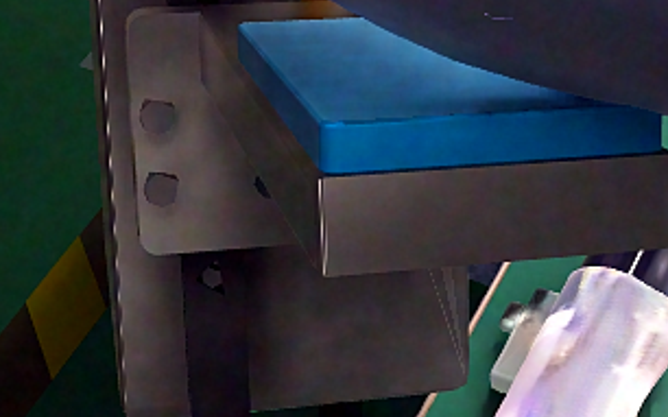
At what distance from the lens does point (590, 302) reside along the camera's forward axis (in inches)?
15.06

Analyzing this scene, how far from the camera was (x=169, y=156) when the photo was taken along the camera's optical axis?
16.9 cm

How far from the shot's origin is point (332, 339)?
19.3 centimetres

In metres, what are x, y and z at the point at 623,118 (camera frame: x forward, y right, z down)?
(0.093, 0.018, -0.005)

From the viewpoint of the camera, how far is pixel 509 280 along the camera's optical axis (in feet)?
1.389

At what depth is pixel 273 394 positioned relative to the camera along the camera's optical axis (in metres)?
0.193

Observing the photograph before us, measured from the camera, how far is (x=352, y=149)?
3.55 inches

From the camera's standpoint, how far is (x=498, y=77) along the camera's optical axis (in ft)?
0.339

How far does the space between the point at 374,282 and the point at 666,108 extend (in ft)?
0.338

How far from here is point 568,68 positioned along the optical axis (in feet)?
0.285

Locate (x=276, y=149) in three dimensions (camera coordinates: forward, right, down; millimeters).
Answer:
(106, -4, -4)

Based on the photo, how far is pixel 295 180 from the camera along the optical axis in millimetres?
97

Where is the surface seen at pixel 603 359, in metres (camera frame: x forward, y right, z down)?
(0.372, 0.066, 0.037)

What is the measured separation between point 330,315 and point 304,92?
0.095 metres
